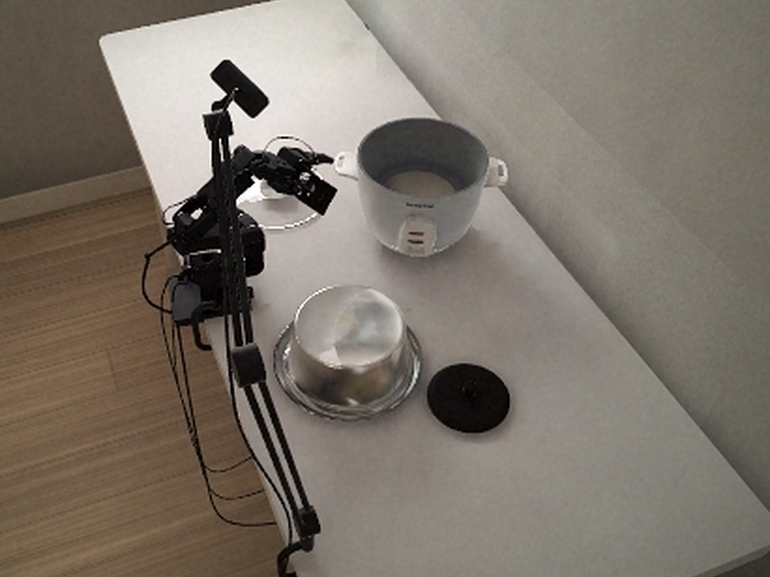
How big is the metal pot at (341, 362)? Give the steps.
Physical size ≈ 20.7 cm
Opposite edges: (313, 413), (391, 298)
Size in the image = √((391 - 313)² + (413 - 298)²) = 139 px
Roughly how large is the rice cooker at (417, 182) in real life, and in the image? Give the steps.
Physical size ≈ 23.6 cm
Opposite edges: (364, 221), (479, 139)
Size in the image = √((479 - 364)² + (221 - 139)²) = 141 px
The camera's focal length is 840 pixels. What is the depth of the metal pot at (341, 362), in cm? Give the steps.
Depth = focal length · physical size / size in the image = 840 · 20.7 / 139 = 125.1 cm
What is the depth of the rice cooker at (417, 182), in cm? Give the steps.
Depth = focal length · physical size / size in the image = 840 · 23.6 / 141 = 140.6 cm
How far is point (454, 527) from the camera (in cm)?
110.6
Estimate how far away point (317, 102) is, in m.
1.79
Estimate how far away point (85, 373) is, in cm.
222.7
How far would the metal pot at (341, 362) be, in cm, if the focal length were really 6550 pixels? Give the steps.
Depth = focal length · physical size / size in the image = 6550 · 20.7 / 139 = 975.4 cm
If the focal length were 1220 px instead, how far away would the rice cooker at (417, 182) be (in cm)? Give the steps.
Depth = focal length · physical size / size in the image = 1220 · 23.6 / 141 = 204.2 cm
